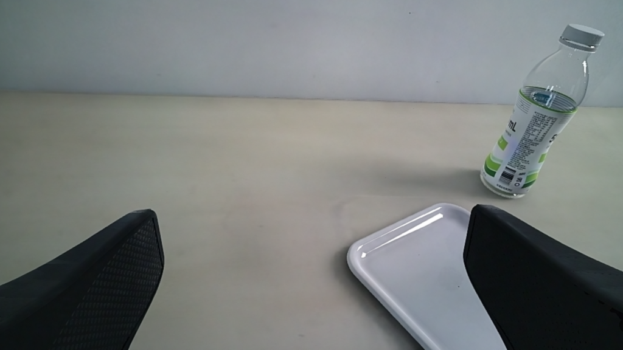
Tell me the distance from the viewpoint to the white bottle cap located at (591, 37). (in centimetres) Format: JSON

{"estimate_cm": 44.0}

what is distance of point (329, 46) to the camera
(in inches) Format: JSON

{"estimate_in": 26.5}

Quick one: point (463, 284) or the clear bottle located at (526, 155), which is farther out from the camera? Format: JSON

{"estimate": "clear bottle located at (526, 155)"}

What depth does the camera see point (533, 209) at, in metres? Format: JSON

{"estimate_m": 0.549}

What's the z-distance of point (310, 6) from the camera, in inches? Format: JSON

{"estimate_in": 24.6}

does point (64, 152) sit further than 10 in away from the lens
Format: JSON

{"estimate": true}

